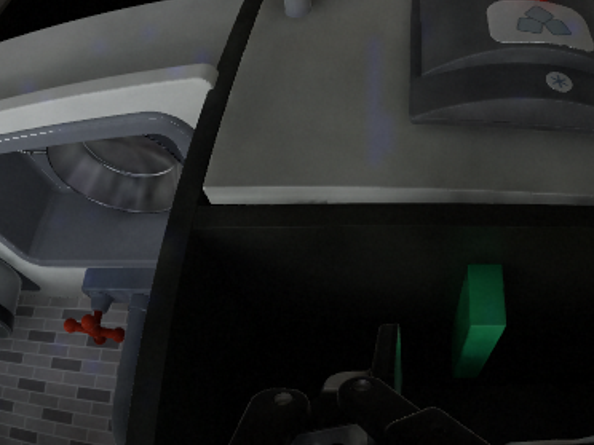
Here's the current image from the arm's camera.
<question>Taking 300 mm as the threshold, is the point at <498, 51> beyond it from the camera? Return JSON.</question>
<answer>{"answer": false}</answer>
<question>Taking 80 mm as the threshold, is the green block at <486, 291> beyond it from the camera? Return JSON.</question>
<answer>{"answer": true}</answer>
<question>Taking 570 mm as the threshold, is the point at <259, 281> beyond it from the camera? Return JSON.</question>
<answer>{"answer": false}</answer>
